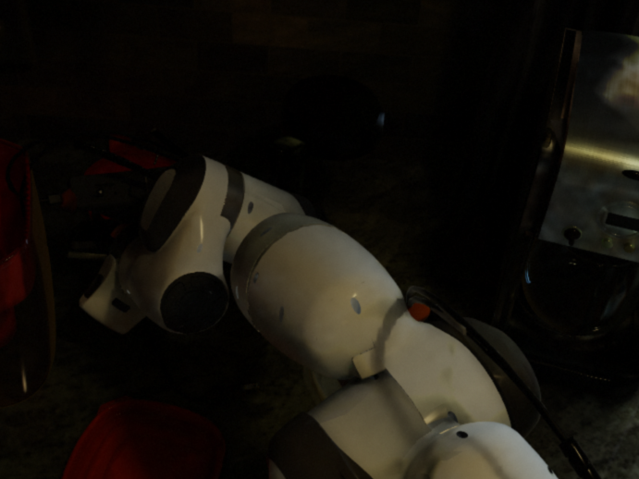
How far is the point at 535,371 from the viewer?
3.821 feet

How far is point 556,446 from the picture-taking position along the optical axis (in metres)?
1.118

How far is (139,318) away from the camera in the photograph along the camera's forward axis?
112.2 cm

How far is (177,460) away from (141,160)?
19.30 inches

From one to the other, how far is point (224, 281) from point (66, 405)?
10.72 inches

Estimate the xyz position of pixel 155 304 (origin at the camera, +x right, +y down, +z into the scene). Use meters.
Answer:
(-0.160, 0.064, 0.979)

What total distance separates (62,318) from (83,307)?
0.124 m

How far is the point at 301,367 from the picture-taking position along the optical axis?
1.178m

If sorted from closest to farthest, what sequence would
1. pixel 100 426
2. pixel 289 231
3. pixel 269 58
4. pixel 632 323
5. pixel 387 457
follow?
pixel 387 457, pixel 289 231, pixel 100 426, pixel 632 323, pixel 269 58

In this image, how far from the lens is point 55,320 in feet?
3.964

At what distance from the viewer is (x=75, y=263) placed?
1.273 metres

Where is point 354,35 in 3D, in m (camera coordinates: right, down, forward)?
(0.046, -0.269, 1.283)

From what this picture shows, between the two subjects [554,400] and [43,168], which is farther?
[43,168]

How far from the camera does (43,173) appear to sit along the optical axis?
1382 millimetres

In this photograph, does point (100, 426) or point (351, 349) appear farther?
point (100, 426)

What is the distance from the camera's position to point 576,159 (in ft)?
3.135

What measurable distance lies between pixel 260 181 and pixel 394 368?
0.383 meters
